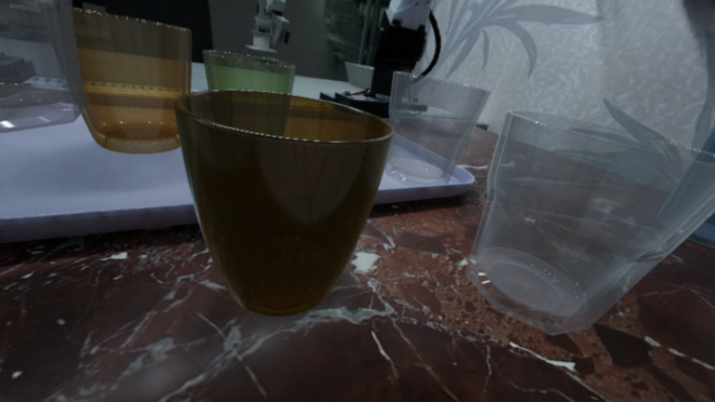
Between the clear glass near column 611, row 214 and the dark amber glass near column 254, row 166, the distance is 4.7 in.
distance from the point at column 285, row 32 to the point at column 112, row 354 is roughly 42.4 in
Between the clear glass near column 611, row 214 and the dark amber glass near column 254, row 166, the one that lies farther from the camera is the clear glass.
The camera is separated from the point at column 112, row 354 by 3.8 in.
Checking the point at column 285, row 32 against the point at column 523, row 336, the farther from the camera turns out to be the point at column 285, row 32.
Along the camera's viewing axis, the point at column 150, row 258 is 5.3 in out.
Measured from the camera, the point at column 176, row 169 is 8.3 in away.
